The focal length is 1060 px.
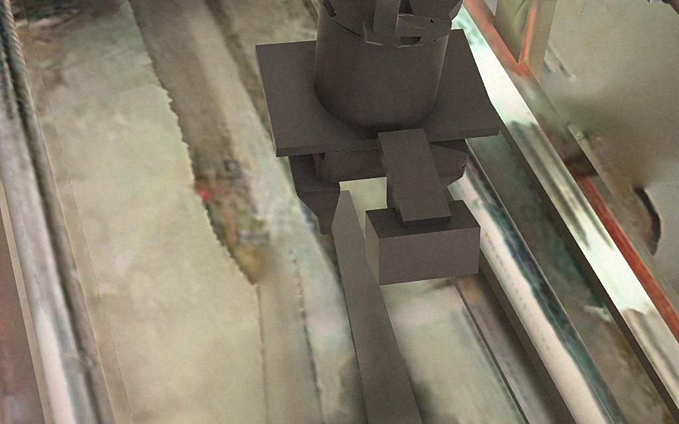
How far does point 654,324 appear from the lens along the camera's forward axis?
0.568 meters

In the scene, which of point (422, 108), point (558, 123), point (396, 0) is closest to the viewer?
point (396, 0)

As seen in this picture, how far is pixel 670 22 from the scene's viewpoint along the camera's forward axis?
173.4 cm

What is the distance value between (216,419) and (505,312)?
0.543 feet

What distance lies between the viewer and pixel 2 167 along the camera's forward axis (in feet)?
1.932

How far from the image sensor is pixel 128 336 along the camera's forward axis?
571 mm

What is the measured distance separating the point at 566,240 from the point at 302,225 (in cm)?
15.4

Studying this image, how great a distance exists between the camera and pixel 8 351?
56.5cm

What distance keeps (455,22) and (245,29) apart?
0.468 feet

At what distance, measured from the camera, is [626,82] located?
164.8 centimetres

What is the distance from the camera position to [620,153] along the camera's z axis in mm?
1558

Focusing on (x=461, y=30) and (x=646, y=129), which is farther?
(x=646, y=129)

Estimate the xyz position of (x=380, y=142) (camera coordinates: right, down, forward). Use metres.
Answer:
(0.017, -0.030, 0.446)

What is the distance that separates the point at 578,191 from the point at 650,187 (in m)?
0.946

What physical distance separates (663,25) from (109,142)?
129.2 centimetres

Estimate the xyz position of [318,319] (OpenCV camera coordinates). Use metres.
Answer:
(-0.011, 0.059, 0.579)

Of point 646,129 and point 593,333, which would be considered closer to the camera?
point 593,333

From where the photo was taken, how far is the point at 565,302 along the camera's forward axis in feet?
1.929

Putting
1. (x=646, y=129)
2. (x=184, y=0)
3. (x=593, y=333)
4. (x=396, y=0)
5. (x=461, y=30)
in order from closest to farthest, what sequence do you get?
(x=396, y=0), (x=461, y=30), (x=593, y=333), (x=184, y=0), (x=646, y=129)

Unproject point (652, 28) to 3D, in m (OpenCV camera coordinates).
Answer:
(0.510, -0.299, 1.724)

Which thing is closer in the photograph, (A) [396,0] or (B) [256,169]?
(A) [396,0]

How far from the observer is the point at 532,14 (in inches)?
27.03

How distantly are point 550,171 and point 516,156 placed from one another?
0.027m
